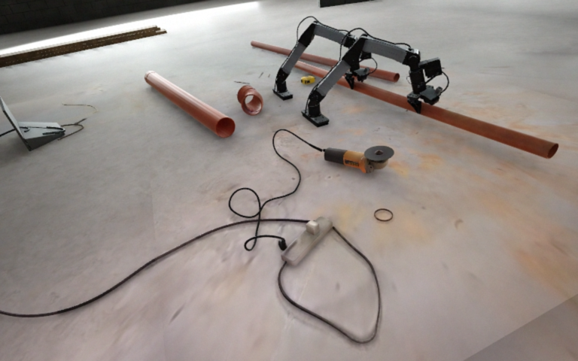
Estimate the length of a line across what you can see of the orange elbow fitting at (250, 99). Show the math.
True size ≈ 12.7 cm
Opposite edges: (242, 108), (258, 92)
Size in pixels = √((258 − 242)² + (108 − 92)²) = 23 px
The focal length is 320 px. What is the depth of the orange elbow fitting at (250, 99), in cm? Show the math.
Distance = focal length × true size / size in pixels = 320 × 12.7 / 23 = 176.7 cm
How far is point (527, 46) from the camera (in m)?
2.26
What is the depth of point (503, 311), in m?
0.71
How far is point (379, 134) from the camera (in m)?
1.46
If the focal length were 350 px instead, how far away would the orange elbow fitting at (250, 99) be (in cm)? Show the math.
Distance = focal length × true size / size in pixels = 350 × 12.7 / 23 = 193.3 cm
